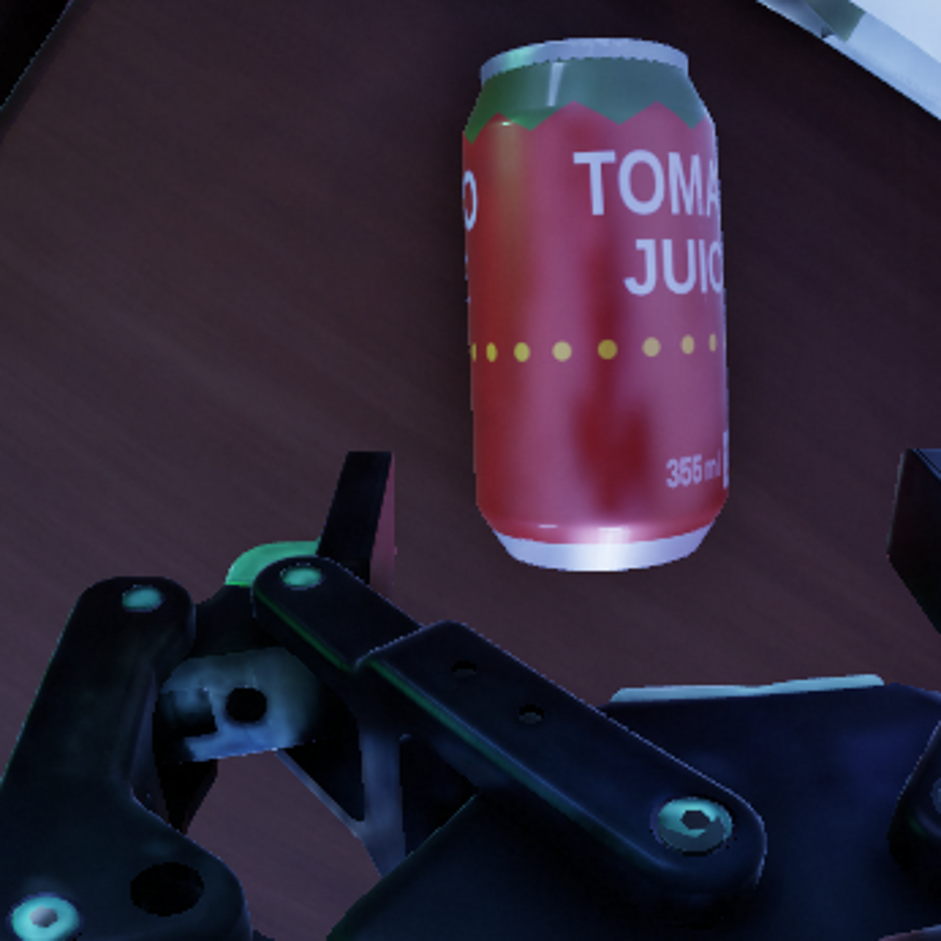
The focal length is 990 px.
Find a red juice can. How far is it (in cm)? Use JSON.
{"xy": [550, 458], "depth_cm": 22.4}
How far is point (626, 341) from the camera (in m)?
0.220
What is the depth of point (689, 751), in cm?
8.6
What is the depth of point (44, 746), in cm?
8.0
